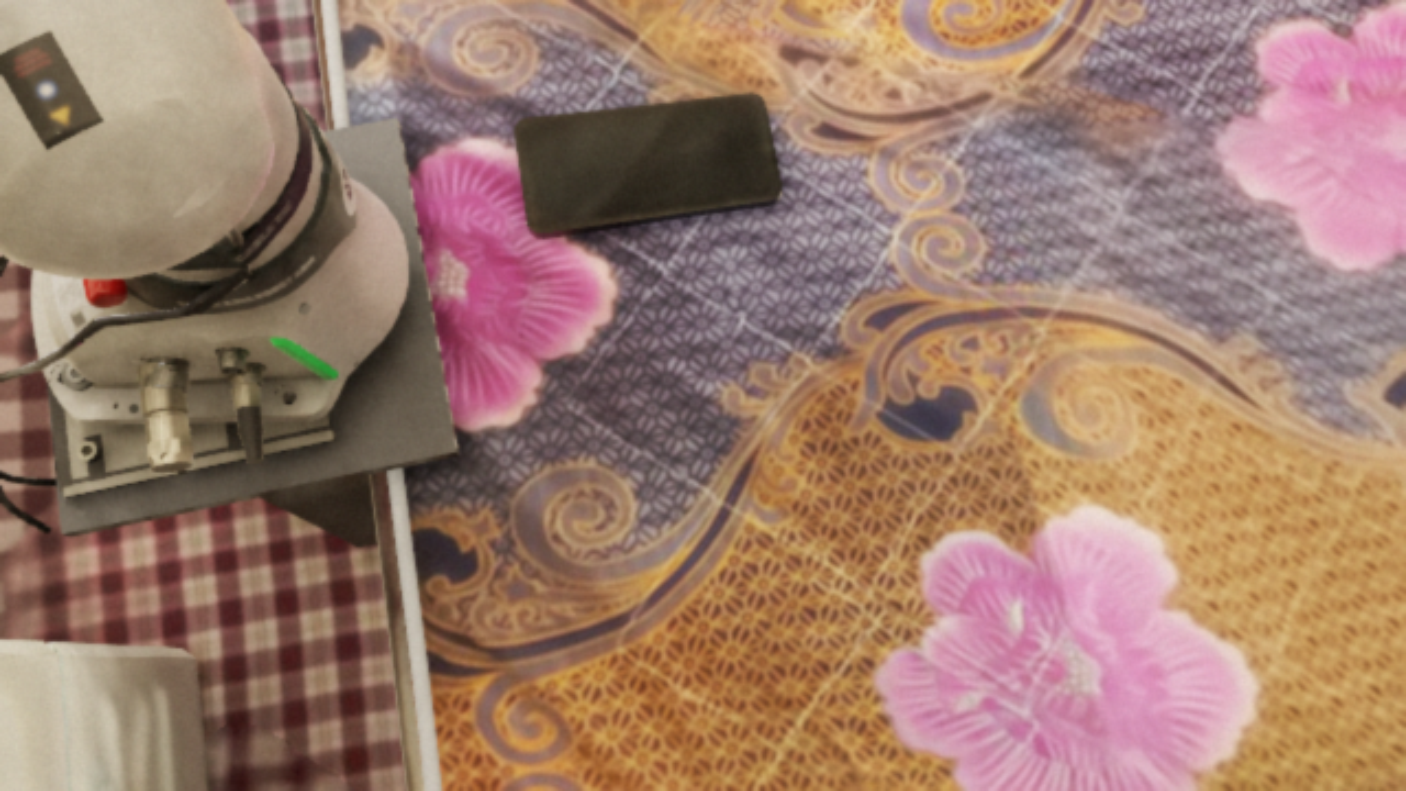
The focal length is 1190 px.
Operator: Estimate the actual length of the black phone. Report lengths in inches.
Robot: 6.7 in, roughly.
